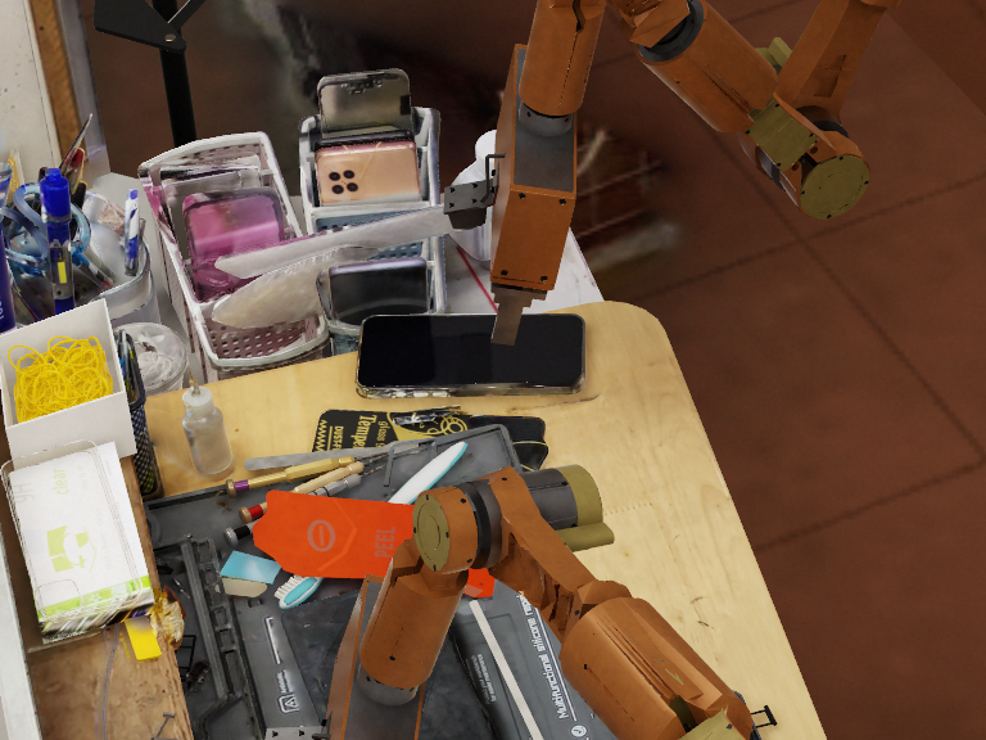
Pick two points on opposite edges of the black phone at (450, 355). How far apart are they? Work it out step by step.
Real size ≈ 16.6 cm
Endpoints: (357, 357), (585, 354)
Apparent size = √((585 - 357)² + (357 - 354)²) = 228 px
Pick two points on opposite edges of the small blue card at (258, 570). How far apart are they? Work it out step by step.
Real size ≈ 3.8 cm
Endpoints: (226, 562), (277, 575)
Apparent size = √((277 - 226)² + (575 - 562)²) = 53 px
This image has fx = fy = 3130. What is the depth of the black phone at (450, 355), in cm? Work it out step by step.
Distance = focal length · real size / apparent size = 3130 · 16.6 / 228 = 227.9 cm
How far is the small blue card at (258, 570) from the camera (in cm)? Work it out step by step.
Distance = focal length · real size / apparent size = 3130 · 3.8 / 53 = 224.4 cm
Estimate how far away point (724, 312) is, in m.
3.477
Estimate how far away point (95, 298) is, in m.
2.330
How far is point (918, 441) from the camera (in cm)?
331.5
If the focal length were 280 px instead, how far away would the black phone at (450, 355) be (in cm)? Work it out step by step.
Distance = focal length · real size / apparent size = 280 · 16.6 / 228 = 20.4 cm
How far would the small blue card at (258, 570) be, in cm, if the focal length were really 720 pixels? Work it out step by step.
Distance = focal length · real size / apparent size = 720 · 3.8 / 53 = 51.6 cm
